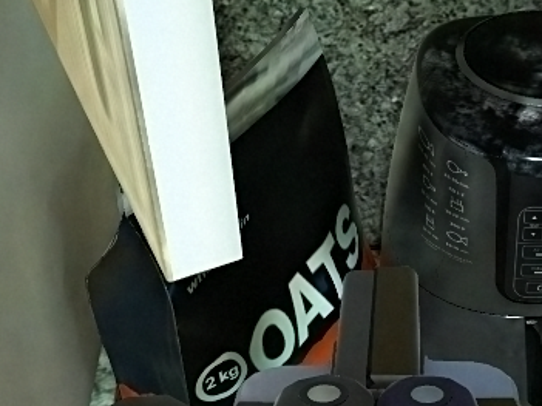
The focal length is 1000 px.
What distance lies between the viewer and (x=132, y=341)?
0.805 metres

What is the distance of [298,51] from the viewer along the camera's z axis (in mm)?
831

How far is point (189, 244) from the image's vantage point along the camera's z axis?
0.231 m

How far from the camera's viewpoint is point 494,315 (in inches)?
30.93

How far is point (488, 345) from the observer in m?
0.806

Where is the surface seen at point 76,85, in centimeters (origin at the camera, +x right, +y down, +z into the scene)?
(-5.5, -3.4, 29.4)

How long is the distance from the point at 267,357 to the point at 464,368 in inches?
27.14

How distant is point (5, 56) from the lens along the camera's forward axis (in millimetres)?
657

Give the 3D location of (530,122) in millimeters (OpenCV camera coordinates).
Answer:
(193, -60, 727)

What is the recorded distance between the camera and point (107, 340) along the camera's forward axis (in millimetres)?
807

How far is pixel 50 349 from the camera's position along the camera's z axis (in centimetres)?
73.5

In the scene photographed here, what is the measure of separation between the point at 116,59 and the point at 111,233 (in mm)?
747

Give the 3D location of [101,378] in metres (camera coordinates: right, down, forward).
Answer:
(-0.138, 0.145, 0.852)

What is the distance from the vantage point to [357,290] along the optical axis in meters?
0.151
